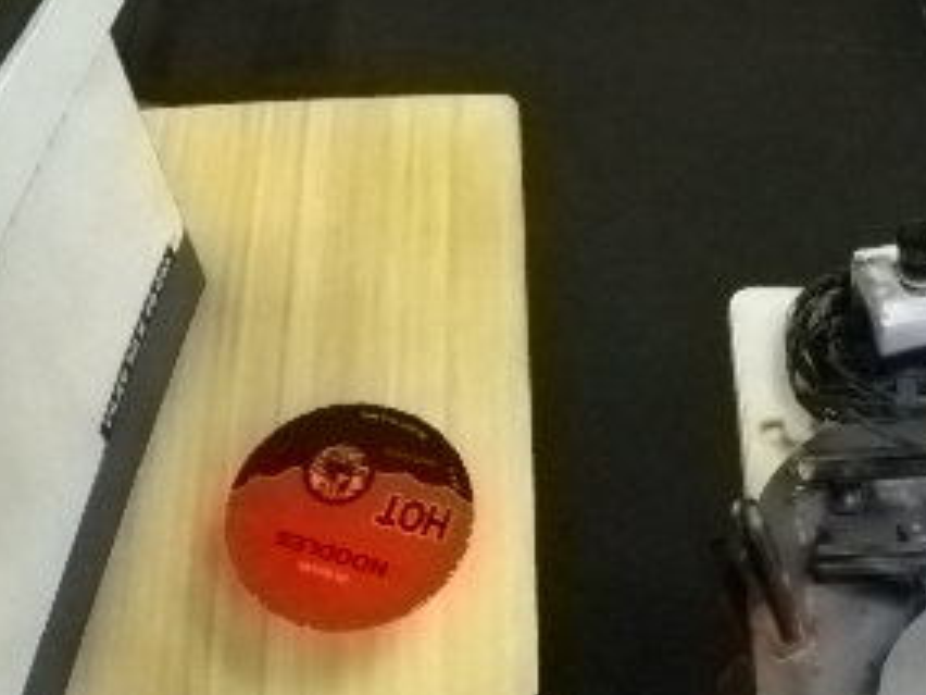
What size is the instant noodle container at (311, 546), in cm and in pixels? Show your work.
True size ≈ 14.4 cm
Edges: (237, 573), (462, 461)
Apparent size = sqrt((462 - 237)^2 + (573 - 461)^2) = 251 px
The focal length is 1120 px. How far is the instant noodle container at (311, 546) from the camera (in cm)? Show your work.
Distance = focal length * true size / apparent size = 1120 * 14.4 / 251 = 64.3 cm
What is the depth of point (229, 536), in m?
0.63
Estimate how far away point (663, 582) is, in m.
1.51
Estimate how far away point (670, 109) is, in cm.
190.4
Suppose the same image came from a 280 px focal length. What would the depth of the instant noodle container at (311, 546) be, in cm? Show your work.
Distance = focal length * true size / apparent size = 280 * 14.4 / 251 = 16.1 cm
